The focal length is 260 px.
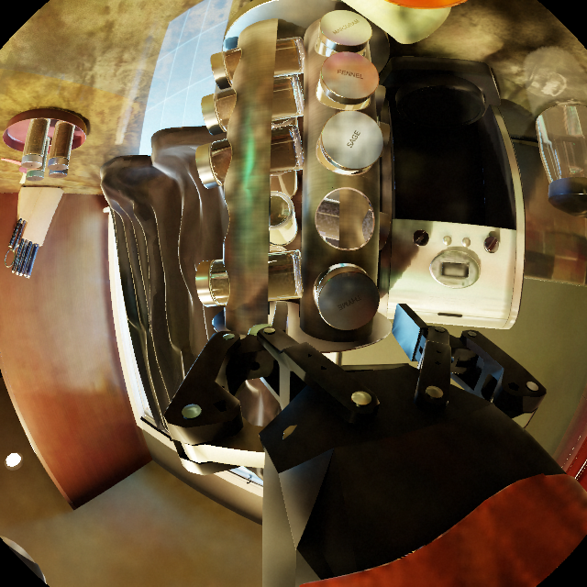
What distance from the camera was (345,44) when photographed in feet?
0.452

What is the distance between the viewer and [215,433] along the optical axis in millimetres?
66

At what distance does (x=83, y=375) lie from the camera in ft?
2.919

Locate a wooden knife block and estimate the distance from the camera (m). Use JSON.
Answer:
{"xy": [37, 224], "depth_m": 0.584}

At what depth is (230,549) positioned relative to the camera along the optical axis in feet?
2.413

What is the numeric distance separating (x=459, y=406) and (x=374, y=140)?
163 mm

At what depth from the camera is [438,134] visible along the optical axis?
0.343 metres

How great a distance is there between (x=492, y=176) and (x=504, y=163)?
0.055 meters

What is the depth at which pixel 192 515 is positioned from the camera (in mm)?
899

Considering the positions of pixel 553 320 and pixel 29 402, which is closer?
pixel 553 320

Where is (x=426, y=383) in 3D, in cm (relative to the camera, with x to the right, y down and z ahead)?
(4.4, 3.0, 7.6)

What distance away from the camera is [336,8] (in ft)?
0.444

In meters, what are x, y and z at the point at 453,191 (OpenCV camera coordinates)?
(0.263, -0.168, 0.355)

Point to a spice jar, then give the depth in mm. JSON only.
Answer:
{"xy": [341, 69], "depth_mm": 139}

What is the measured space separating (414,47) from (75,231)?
1239 mm

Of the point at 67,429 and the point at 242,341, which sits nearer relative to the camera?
the point at 242,341

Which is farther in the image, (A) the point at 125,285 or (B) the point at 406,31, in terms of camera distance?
(A) the point at 125,285

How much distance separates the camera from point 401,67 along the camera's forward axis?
0.220 m

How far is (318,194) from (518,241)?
25.0cm
